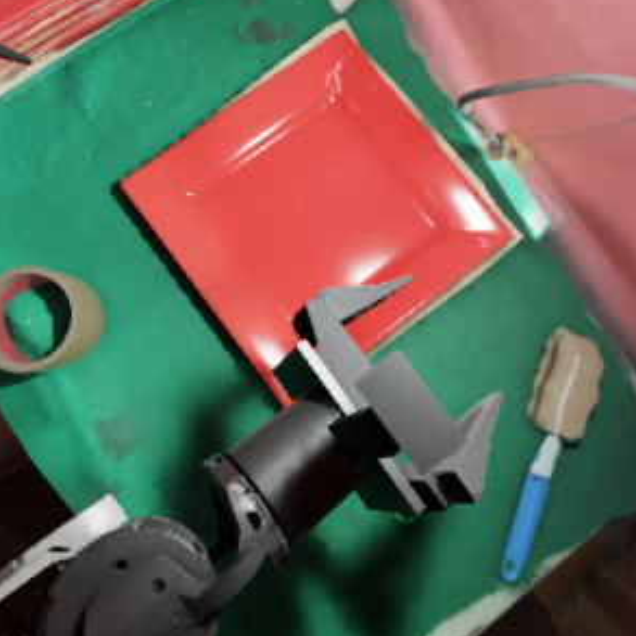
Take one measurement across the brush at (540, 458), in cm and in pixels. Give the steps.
Real size ≈ 22.1 cm
Endpoints: (501, 578), (582, 336)
Apparent size = √((582 - 501)² + (578 - 336)²) = 255 px
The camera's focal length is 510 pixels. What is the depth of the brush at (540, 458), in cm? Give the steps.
Distance from the camera = focal length × real size / apparent size = 510 × 22.1 / 255 = 44.2 cm
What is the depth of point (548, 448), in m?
0.446
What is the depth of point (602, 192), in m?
0.429
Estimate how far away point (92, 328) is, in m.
0.445
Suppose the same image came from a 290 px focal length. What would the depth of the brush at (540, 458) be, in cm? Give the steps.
Distance from the camera = focal length × real size / apparent size = 290 × 22.1 / 255 = 25.1 cm
